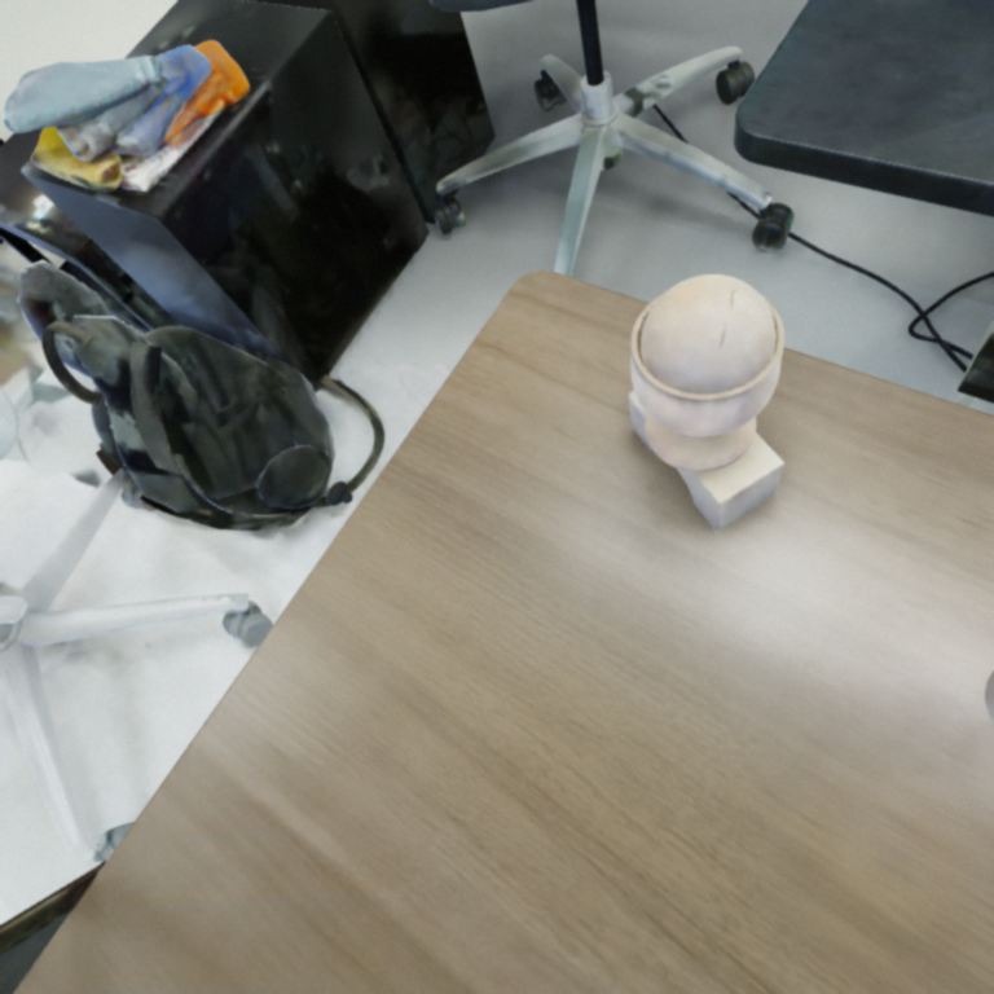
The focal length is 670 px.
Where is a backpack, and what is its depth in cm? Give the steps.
Position in the image: (203, 463)
Edges: (174, 516), (227, 344)
Size in the image = sqrt((227 - 174)^2 + (516 - 344)^2) = 180 px
Physical size: about 31.3 cm
Depth = focal length * physical size / size in the image = 670 * 31.3 / 180 = 116.5 cm
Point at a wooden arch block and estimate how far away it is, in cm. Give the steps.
Position in the image: (728, 493)
Edges: (693, 501), (780, 458)
Size in the image = sqrt((780 - 693)^2 + (501 - 458)^2) = 97 px
Physical size: about 3.8 cm
Depth = focal length * physical size / size in the image = 670 * 3.8 / 97 = 26.2 cm
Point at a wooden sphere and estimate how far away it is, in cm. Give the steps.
Position in the image: (731, 326)
Edges: (641, 334), (776, 334)
Size in the image = 776 - 641 = 135 px
Physical size: about 4.0 cm
Depth = focal length * physical size / size in the image = 670 * 4.0 / 135 = 19.9 cm
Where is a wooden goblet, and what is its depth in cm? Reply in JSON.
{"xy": [707, 448], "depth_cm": 25.2}
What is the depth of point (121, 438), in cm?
103.6
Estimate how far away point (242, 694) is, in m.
0.298
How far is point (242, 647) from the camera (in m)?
1.067
